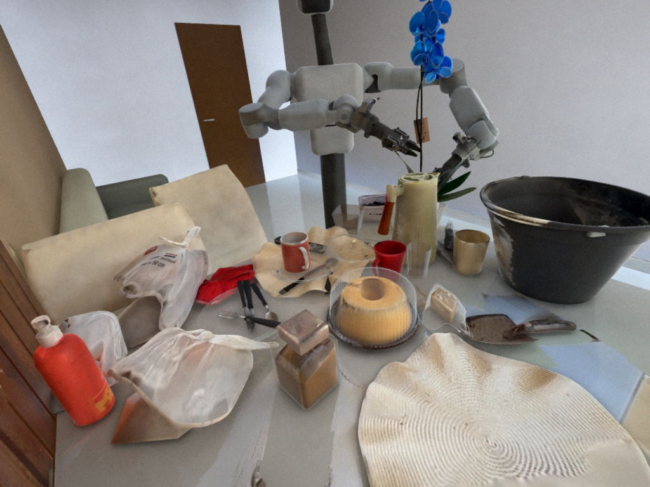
- the black bucket at (540, 215) camera distance (millimetres): 858
- the tied white plastic bag at (174, 295) distance from viewpoint (millimetres): 721
- the black-handled fork at (271, 322) camera depth (millimetres): 687
- the red-orange pump bottle at (58, 350) range from camera (millimetres): 475
- depth reading for the point at (310, 230) (millimetres): 1146
- the red-orange pump bottle at (58, 350)–the tied white plastic bag at (174, 295) distance (millimetres): 257
- camera-to-point at (558, 460) distance (millimetres): 433
- camera depth of the point at (481, 125) (millimetres): 1047
